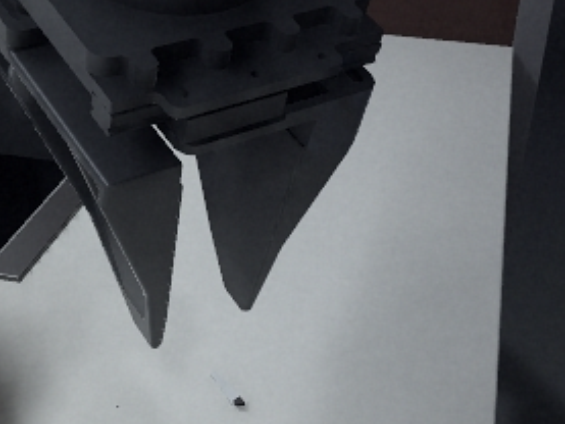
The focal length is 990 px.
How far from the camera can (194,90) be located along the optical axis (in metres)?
0.227

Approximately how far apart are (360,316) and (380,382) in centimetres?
4.3

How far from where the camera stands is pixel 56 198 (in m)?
0.482

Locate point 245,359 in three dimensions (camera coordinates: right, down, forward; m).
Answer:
(-0.014, 0.057, 0.378)

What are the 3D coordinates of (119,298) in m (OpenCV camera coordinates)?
(-0.069, 0.037, 0.412)

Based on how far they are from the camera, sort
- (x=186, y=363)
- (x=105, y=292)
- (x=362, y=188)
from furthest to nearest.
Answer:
(x=362, y=188)
(x=105, y=292)
(x=186, y=363)

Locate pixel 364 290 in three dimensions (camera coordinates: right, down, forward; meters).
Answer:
(0.035, 0.034, 0.425)

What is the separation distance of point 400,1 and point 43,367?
0.435m

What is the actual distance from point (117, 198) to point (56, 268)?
0.212 meters

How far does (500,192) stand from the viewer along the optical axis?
1.674ft

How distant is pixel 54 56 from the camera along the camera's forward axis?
0.254 meters

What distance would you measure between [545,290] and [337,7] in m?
1.834

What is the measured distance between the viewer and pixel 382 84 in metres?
0.637

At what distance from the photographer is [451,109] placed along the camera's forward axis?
1.986 feet

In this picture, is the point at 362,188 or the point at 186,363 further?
the point at 362,188

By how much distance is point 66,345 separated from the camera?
382 millimetres

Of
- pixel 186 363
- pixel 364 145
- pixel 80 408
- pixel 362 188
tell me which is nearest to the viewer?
pixel 80 408

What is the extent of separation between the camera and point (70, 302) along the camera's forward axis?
0.408 metres

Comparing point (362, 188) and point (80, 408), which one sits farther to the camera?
point (362, 188)

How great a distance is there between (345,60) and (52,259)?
22.3cm

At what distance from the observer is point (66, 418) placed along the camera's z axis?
1.128 ft

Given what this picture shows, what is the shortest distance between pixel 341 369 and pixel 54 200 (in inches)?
7.21
